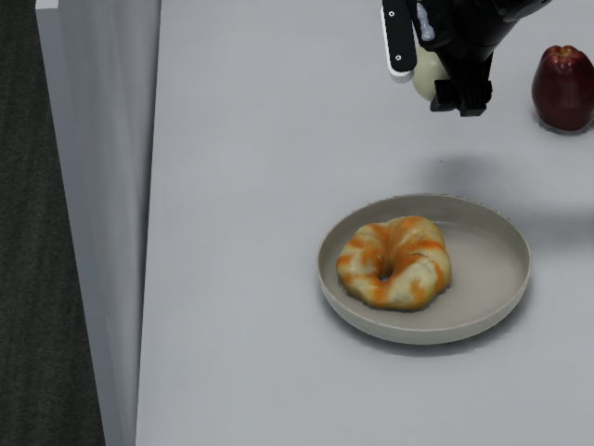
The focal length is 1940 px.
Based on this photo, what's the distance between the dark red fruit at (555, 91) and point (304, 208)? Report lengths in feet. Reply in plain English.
About 1.0 feet.

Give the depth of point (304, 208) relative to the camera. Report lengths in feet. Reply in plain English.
Close to 6.5 feet.

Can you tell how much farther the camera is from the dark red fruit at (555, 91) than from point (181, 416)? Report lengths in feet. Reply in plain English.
Just about 0.9 feet.

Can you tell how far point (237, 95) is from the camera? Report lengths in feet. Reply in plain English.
7.1 feet or so.

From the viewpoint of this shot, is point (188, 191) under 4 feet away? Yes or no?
No

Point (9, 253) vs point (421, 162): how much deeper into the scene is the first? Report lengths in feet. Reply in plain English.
Around 3.7 feet, I think.

